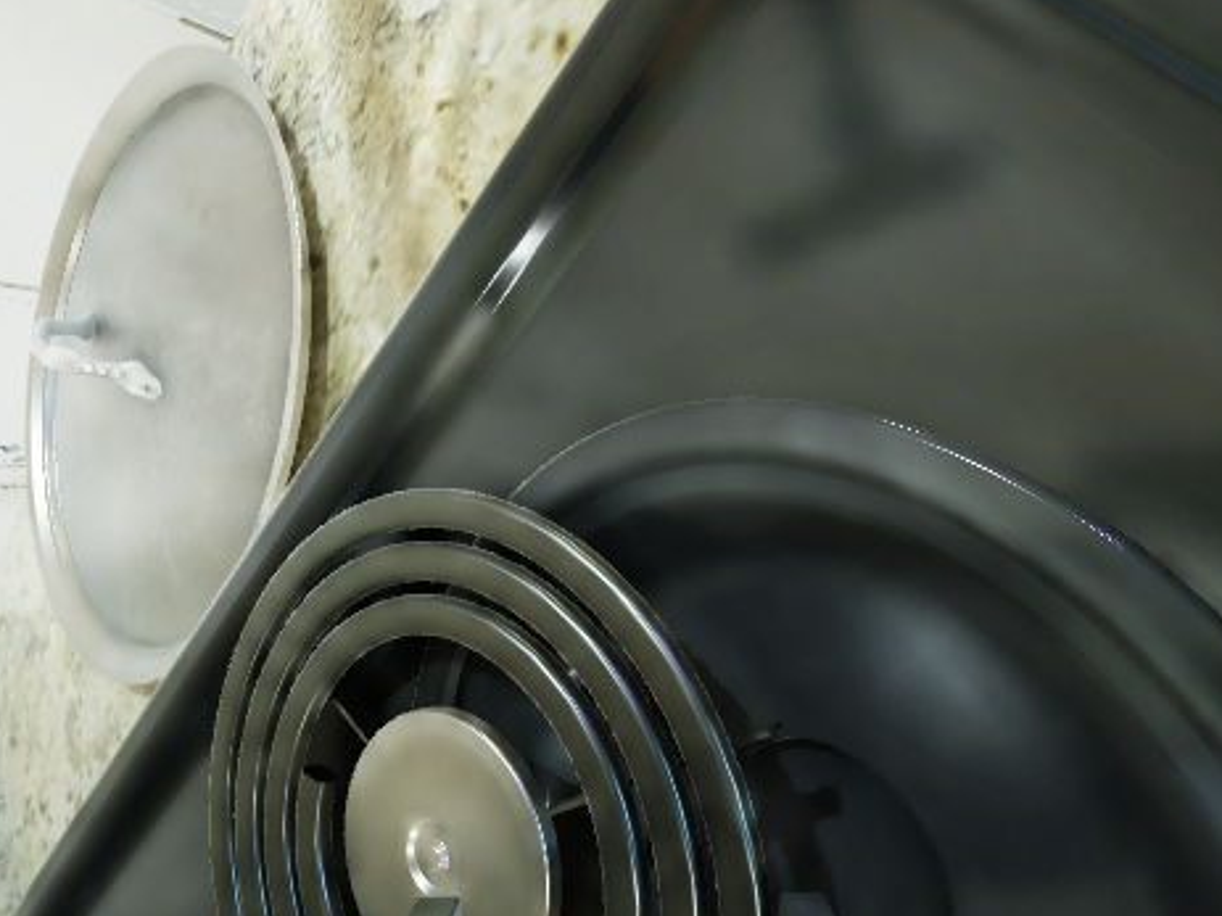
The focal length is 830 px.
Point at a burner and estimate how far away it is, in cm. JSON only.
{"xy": [452, 811], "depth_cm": 16.7}
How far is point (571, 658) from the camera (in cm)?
15.5
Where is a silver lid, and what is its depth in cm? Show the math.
Location: (162, 241)
Endpoints: (143, 683), (192, 45)
Span in pixels = √((192 - 143)² + (683 - 45)²) = 640 px
Physical span ≈ 30.9 cm
Depth = focal length · physical span / span in pixels = 830 · 30.9 / 640 = 40.1 cm
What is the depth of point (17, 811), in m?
0.504
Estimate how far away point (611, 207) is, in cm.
16.9
